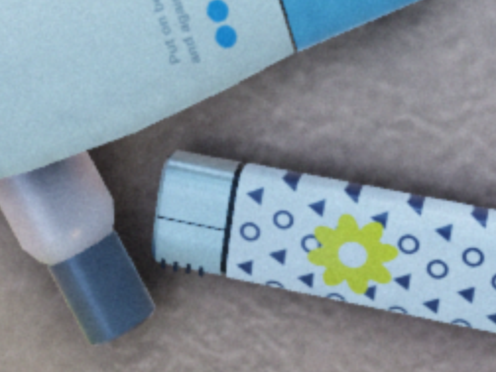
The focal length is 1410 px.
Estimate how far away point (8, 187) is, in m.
0.274
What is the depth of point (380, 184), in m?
0.278
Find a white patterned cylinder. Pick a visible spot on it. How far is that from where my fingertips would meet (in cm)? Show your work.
Where the fingertips would meet: at (306, 34), depth ≈ 11.2 cm
White patterned cylinder: at (420, 266), depth ≈ 26.6 cm
Forward = object depth - fingertip depth = 26.6 - 11.2 = 15.4 cm
Right of the fingertips ≈ 3.2 cm
Down from the fingertips ≈ 4.0 cm
Distance = √(forward² + right² + down²) = √(15.4² + 3.2² + 4.0²) = 16.2 cm
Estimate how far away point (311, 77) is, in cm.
27.7
